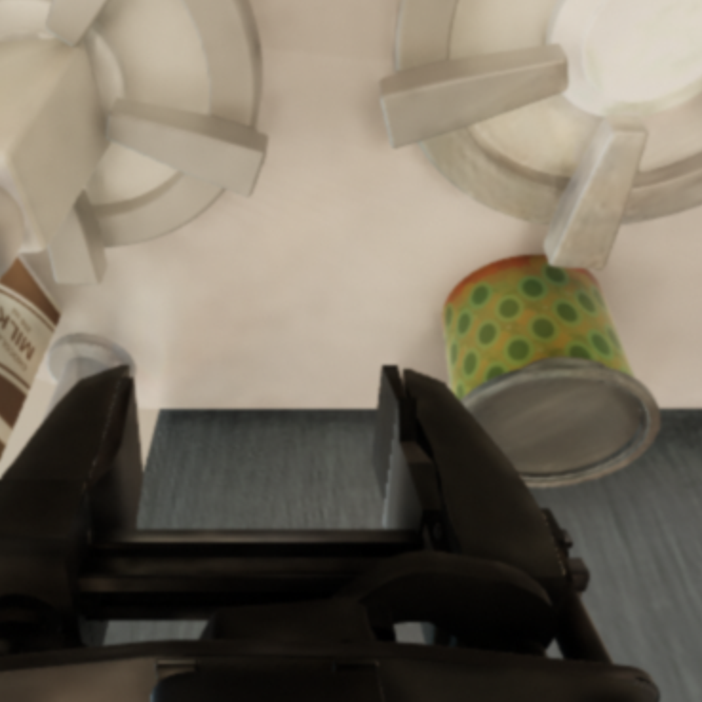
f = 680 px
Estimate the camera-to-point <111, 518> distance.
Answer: 10.9 centimetres
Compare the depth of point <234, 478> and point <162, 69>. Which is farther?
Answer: point <234, 478>
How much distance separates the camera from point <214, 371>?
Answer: 30.5 centimetres
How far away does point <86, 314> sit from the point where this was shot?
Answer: 27.7 centimetres
